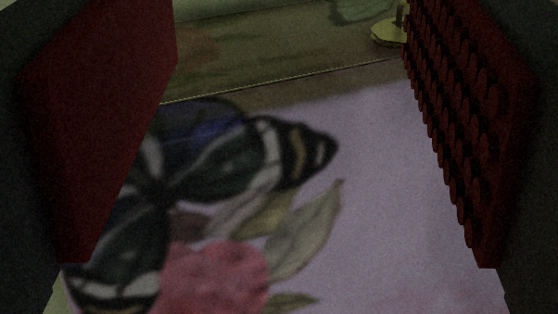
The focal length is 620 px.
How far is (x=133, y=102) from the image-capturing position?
0.08 meters

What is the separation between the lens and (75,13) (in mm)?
69

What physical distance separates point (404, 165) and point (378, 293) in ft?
0.17

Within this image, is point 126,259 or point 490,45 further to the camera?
point 126,259

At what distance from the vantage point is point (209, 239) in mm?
176

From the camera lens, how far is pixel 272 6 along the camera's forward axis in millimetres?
237

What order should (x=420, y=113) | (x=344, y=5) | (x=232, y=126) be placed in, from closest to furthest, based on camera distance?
(x=232, y=126) < (x=420, y=113) < (x=344, y=5)

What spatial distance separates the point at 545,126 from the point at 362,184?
13.7 cm

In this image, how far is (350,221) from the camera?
0.20 m

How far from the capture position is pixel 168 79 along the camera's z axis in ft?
0.34

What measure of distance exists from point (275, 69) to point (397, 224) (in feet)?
0.21

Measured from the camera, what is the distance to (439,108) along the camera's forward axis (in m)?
0.08

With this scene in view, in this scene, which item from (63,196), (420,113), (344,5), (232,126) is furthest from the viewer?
(344,5)

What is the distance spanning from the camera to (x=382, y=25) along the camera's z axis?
0.21 metres

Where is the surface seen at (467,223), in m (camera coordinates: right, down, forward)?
(0.020, 0.007, 0.065)

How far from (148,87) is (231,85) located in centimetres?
9.0

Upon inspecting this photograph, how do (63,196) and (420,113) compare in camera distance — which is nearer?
(63,196)

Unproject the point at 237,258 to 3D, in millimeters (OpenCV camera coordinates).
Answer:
(-12, 30, 184)

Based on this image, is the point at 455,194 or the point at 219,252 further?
the point at 219,252

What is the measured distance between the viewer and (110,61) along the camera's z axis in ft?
0.24

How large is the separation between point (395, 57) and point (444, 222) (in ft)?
0.20

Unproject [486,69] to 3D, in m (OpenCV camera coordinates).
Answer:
(0.020, -0.008, 0.059)
